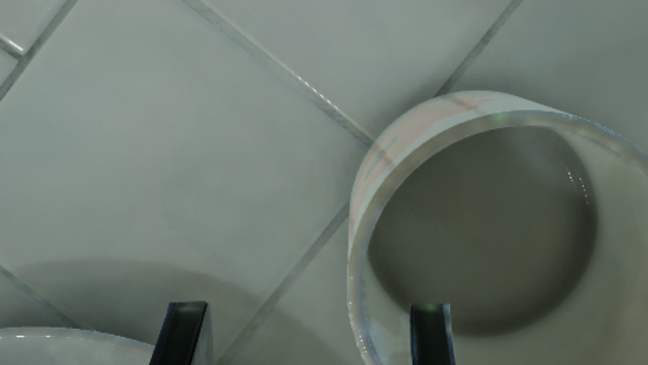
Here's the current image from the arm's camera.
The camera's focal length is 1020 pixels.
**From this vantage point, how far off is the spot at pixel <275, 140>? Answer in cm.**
33.6 centimeters.

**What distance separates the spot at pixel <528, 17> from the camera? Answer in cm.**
About 32.8 centimeters from the camera.

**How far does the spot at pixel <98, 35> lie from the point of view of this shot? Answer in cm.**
The spot at pixel <98, 35> sits about 33.3 centimeters away.

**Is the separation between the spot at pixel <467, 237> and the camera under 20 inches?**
yep

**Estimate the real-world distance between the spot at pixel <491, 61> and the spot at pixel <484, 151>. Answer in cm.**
approx 3.0 centimeters

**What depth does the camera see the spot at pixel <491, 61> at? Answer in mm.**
Roughly 330 millimeters.

